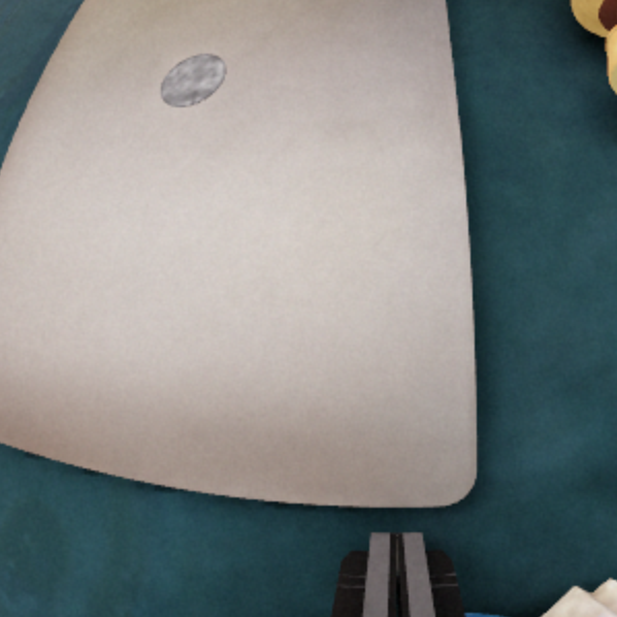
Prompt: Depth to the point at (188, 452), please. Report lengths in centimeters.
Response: 13.0 cm

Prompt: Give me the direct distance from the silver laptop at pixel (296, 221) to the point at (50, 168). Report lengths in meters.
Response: 0.119 m

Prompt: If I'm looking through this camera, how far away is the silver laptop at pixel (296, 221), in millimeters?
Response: 140 mm

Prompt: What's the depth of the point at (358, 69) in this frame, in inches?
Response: 6.0 in

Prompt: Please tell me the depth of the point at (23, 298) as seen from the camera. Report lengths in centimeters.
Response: 15.5 cm

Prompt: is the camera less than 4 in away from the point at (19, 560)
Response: no

